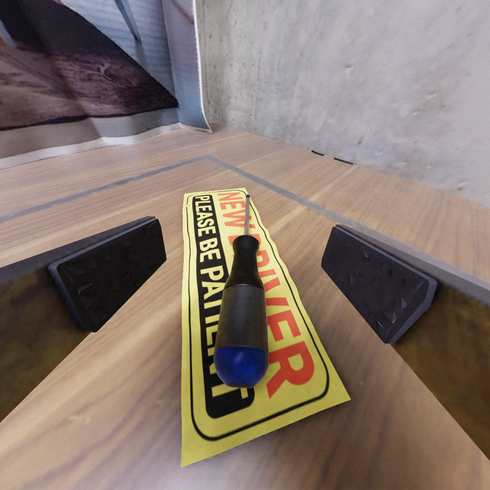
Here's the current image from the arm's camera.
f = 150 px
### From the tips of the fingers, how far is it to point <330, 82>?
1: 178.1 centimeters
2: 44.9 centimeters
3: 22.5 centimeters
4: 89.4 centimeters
2

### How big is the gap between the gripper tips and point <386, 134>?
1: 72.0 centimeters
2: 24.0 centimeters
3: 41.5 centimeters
3

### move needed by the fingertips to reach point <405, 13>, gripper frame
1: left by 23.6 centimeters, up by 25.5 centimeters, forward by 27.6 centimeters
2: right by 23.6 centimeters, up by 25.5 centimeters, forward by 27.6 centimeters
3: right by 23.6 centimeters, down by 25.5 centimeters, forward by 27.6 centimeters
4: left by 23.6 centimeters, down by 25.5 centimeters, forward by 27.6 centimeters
2

